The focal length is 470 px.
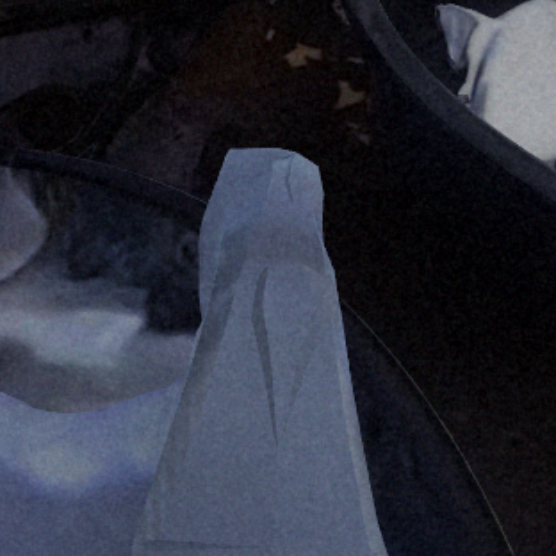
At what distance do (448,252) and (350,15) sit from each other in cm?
22.1

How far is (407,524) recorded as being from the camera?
193 millimetres

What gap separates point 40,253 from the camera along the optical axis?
22.9cm

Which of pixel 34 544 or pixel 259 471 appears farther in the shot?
pixel 34 544

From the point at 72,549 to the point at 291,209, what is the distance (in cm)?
13.2

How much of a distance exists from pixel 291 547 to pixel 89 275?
0.190 metres

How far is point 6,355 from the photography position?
0.642 ft

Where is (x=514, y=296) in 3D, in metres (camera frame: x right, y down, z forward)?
(0.206, 0.016, 0.435)

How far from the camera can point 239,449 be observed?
74mm

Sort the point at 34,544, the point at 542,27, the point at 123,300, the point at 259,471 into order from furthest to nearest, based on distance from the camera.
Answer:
the point at 542,27 > the point at 123,300 > the point at 34,544 > the point at 259,471

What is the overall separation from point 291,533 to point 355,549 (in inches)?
0.45

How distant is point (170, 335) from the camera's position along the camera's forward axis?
0.216 meters

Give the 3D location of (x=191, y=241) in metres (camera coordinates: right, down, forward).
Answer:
(-0.044, -0.018, 0.228)

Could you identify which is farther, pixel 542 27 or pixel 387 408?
pixel 542 27

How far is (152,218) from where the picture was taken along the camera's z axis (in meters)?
0.228

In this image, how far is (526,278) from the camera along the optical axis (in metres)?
0.393

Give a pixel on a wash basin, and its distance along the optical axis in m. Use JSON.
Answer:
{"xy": [61, 212], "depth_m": 0.233}

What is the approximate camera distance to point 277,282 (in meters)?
0.088
